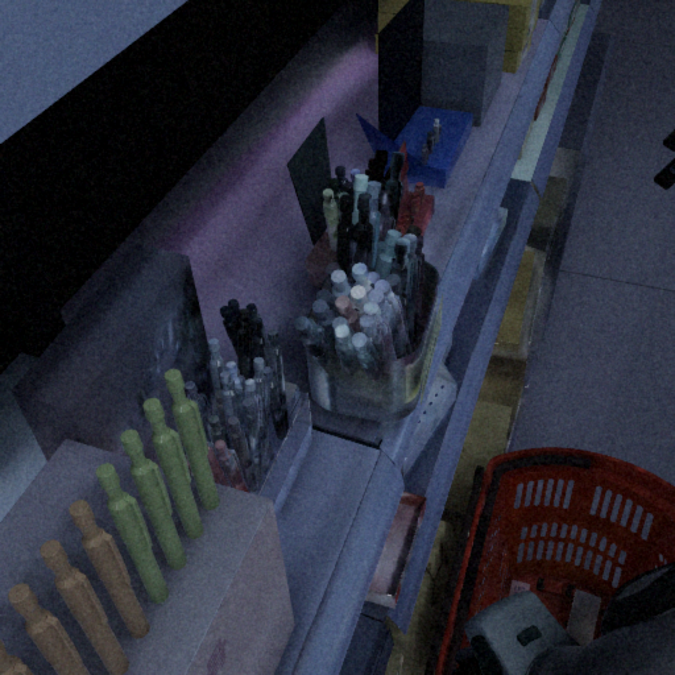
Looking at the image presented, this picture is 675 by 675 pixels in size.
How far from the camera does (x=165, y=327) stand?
0.494 meters

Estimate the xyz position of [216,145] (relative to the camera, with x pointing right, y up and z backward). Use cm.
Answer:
(-15.2, 24.2, -94.6)

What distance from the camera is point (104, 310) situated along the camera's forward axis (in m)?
0.469

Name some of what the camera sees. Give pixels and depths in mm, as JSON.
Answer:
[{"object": "red plastic basket", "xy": [591, 471], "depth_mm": 1214}, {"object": "blue-grey pen", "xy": [215, 355], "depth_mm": 500}, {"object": "green pen", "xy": [152, 575], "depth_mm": 340}]

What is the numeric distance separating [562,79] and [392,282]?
1.327 meters

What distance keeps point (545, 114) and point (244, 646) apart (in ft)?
4.635

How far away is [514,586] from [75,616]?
119.0 cm

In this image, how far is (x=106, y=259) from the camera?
78.5cm

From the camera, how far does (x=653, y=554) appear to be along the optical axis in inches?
47.16

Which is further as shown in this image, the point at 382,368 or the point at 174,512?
the point at 382,368

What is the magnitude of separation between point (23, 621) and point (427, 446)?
0.665 meters

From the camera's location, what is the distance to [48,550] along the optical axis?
27.0 cm

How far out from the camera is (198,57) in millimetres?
872

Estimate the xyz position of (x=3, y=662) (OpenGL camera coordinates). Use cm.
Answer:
(-11.3, -11.0, -25.4)

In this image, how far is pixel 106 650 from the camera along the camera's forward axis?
31.6 cm

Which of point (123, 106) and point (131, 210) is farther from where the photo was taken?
point (131, 210)

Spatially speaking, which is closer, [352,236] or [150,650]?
[150,650]

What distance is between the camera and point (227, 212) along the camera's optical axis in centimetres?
83.8
